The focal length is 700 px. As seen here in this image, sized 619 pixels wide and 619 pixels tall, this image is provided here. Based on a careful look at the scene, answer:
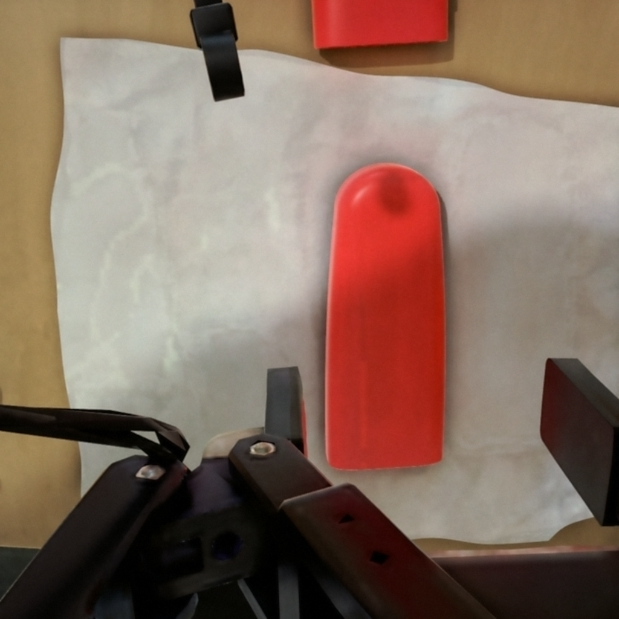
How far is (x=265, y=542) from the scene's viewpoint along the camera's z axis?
11.9 centimetres

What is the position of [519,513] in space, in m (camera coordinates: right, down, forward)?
(0.085, 0.083, 0.284)

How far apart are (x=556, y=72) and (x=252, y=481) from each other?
0.606ft

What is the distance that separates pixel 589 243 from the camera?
0.249 meters

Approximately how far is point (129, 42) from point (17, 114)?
0.043 metres

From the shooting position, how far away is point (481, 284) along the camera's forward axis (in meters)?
0.252

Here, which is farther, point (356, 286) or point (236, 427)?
point (236, 427)

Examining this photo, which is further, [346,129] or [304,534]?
[346,129]

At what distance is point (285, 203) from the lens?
0.774 feet

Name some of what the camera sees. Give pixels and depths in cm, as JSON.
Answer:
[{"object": "red case", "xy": [375, 389], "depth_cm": 23.8}]

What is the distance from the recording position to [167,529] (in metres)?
0.111

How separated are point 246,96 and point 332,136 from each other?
30mm

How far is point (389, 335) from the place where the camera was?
0.232 metres

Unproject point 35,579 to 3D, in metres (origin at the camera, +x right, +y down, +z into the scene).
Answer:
(-0.035, 0.035, 0.089)

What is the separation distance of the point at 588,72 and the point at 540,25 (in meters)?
0.023

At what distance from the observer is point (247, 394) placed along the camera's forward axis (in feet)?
0.846

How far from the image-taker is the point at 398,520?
280mm
